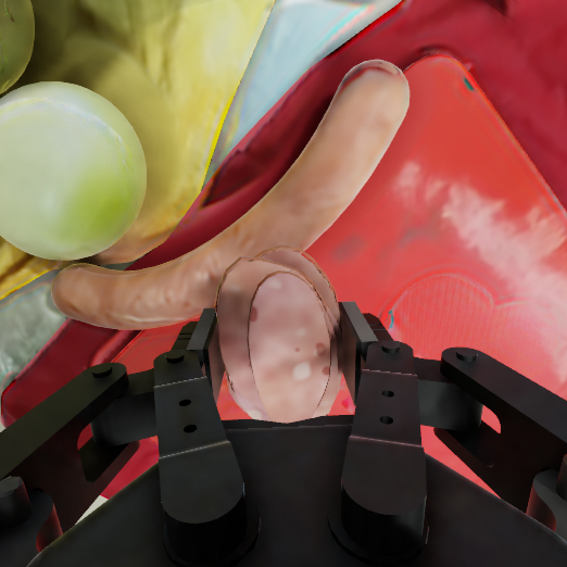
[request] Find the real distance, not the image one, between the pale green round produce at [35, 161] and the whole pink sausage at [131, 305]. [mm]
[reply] 75 millimetres
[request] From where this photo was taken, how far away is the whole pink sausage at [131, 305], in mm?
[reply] 199 millimetres
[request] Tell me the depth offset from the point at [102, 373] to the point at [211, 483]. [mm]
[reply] -45 millimetres
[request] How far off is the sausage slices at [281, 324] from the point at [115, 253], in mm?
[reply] 133 millimetres
